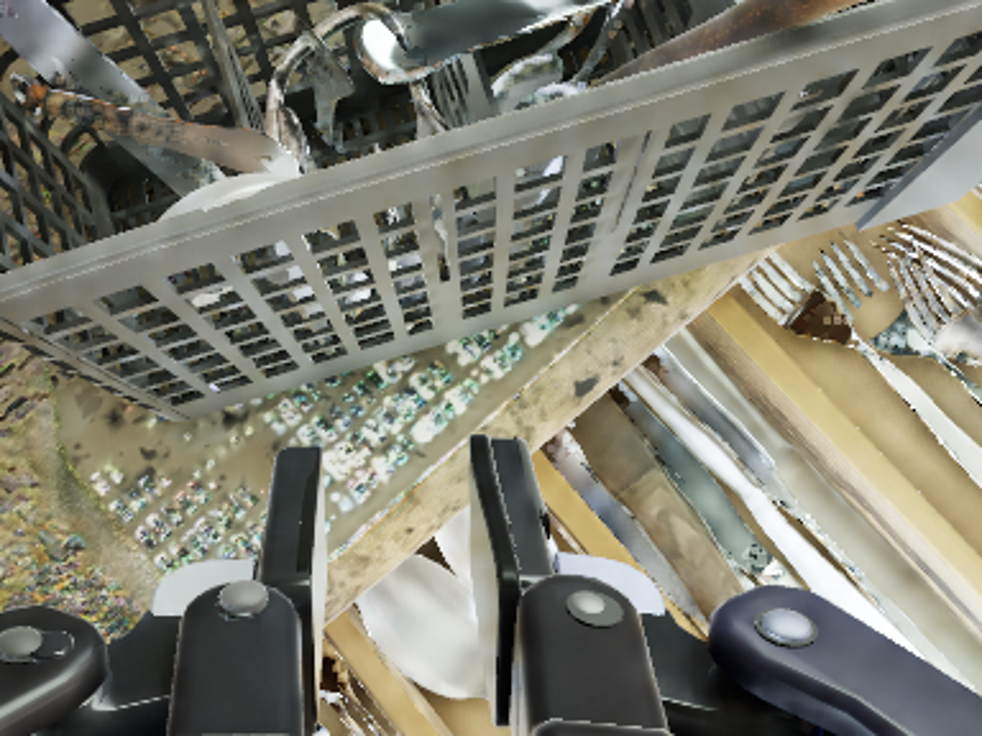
Query: After going 1.4 in forward, am I still short of the metal utensil at <402, 49>?
a) No b) Yes
Result: b)
Query: I need the offset from my fingertips to the dark grey cutlery basket at <944, 108> along my own left/right, up/down and forward/back axes.
a) right: 4.9 in, up: 1.6 in, forward: 4.0 in b) left: 4.9 in, up: 1.6 in, forward: 4.0 in c) right: 4.9 in, down: 1.6 in, forward: 4.0 in d) left: 4.9 in, down: 1.6 in, forward: 4.0 in
Result: a)
Query: how much distance between gripper fingers and the knife at <673, 527>
a) 10.3 in b) 37.7 in c) 19.7 in d) 72.0 in
Result: a)
Query: Gripper aimed at the metal utensil at <402, 49>, within 1 in?
a) No b) Yes
Result: a)
Query: Along the approach vector, what's the offset from the TCP to the table knife at <868, 553>?
a) 7.7 in b) 15.4 in
Result: a)
Query: what move, relative to the hand itself, reaches the point at <494, 111>
a) right: 0.9 in, down: 1.6 in, forward: 3.8 in b) left: 0.9 in, up: 1.6 in, forward: 3.8 in c) left: 0.9 in, down: 1.6 in, forward: 3.8 in d) right: 0.9 in, up: 1.6 in, forward: 3.8 in
Result: d)
Query: Give the straight-line distance between the silver fork at <806, 315> and the tool tip.
a) 2.6 in b) 5.6 in c) 26.6 in d) 12.2 in
Result: d)
